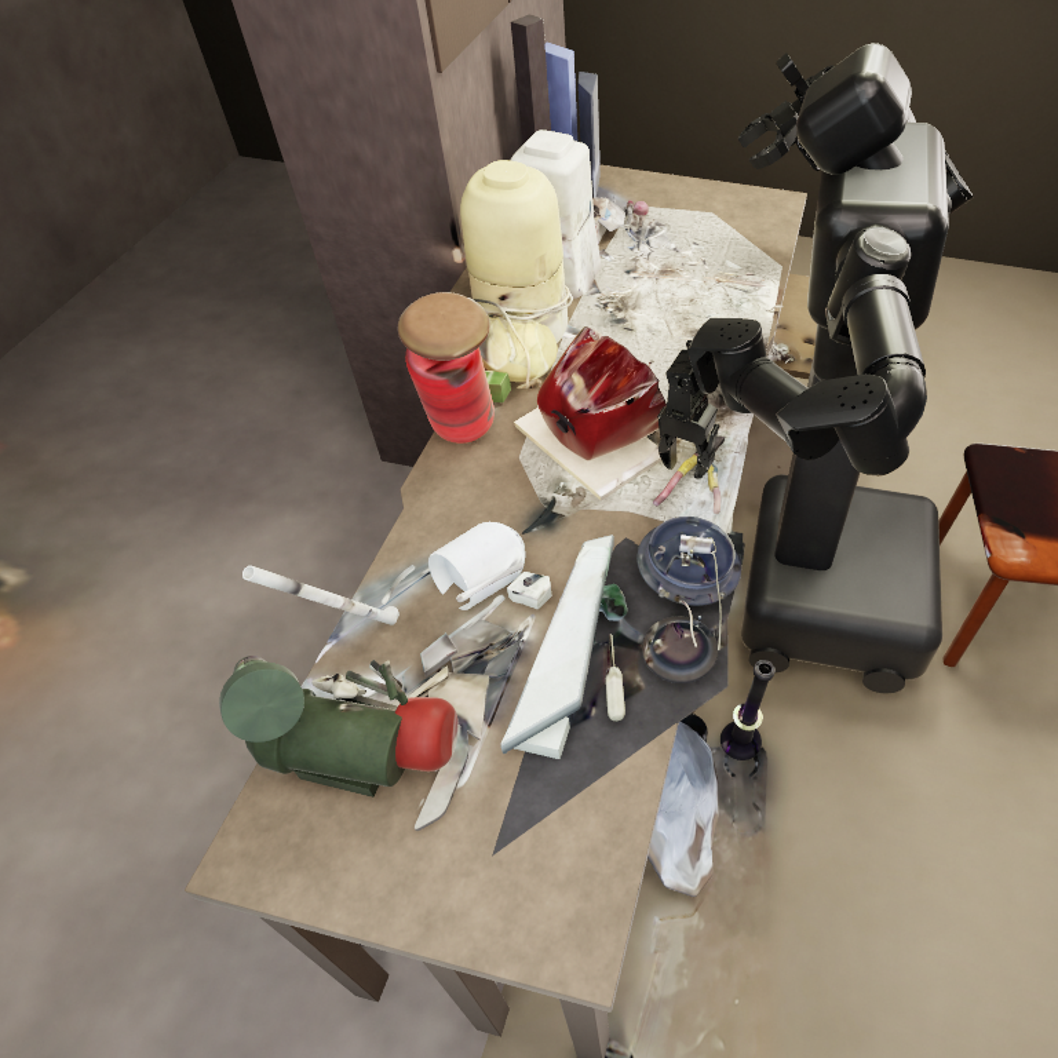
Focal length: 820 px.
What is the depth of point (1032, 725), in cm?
200.9
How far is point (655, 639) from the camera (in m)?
1.257
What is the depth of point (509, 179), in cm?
150.2
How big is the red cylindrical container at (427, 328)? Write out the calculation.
Real size ≈ 27.6 cm
Edge pixels: (442, 292), (449, 440)
Size in the image = √((449 - 442)² + (440 - 292)²) = 148 px
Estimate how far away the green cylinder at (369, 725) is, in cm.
102.6
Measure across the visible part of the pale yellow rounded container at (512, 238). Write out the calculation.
Real size ≈ 40.4 cm
Edge pixels: (500, 159), (534, 378)
Size in the image = √((534 - 500)² + (378 - 159)²) = 222 px
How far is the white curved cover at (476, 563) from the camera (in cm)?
132.7
